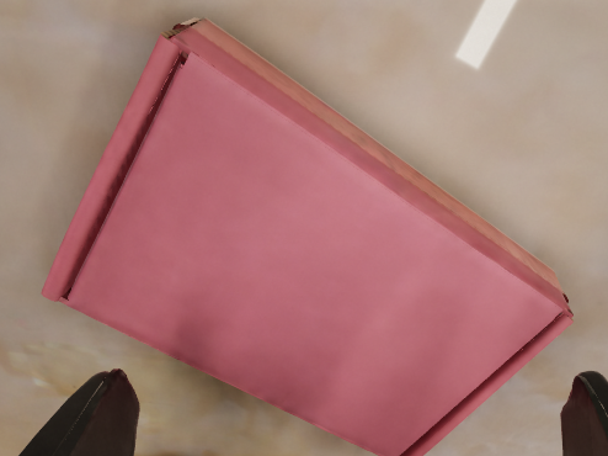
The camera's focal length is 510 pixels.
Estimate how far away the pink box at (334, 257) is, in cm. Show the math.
Physical size ≈ 13.0 cm
Endpoints: (106, 148), (537, 354)
Apparent size = √((537 − 106)² + (354 − 148)²) = 478 px
Distance from the camera = focal length × physical size ÷ apparent size = 510 × 13.0 ÷ 478 = 13.9 cm
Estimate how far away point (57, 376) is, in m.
0.19
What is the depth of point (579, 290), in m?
0.17
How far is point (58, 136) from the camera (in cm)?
14.2
